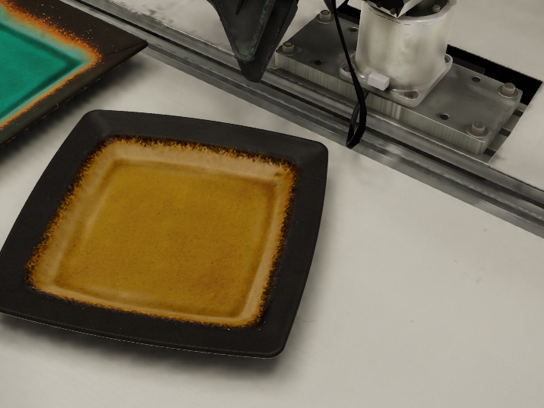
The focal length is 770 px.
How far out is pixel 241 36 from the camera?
0.561m

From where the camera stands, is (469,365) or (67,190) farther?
(67,190)

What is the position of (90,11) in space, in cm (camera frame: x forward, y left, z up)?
(76.4, 17.8, 18.9)

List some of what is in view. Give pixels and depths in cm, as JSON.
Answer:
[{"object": "yellow brown square plate", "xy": [188, 245], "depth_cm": 53.9}]

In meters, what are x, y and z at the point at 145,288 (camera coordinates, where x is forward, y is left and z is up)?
(0.512, 0.083, -0.056)

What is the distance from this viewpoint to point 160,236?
544mm

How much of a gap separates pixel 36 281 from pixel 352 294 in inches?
8.16

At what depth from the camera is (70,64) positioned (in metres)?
0.677

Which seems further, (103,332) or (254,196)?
(254,196)

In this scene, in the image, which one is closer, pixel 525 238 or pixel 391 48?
pixel 525 238

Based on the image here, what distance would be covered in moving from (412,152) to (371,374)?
0.220 meters

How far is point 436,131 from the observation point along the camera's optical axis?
0.621 m

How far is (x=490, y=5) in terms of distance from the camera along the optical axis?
759 millimetres

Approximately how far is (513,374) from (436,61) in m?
0.265

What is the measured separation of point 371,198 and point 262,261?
0.108 metres

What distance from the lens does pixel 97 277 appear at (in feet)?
1.699

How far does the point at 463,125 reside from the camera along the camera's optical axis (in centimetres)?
61.2

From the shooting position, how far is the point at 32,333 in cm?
49.6
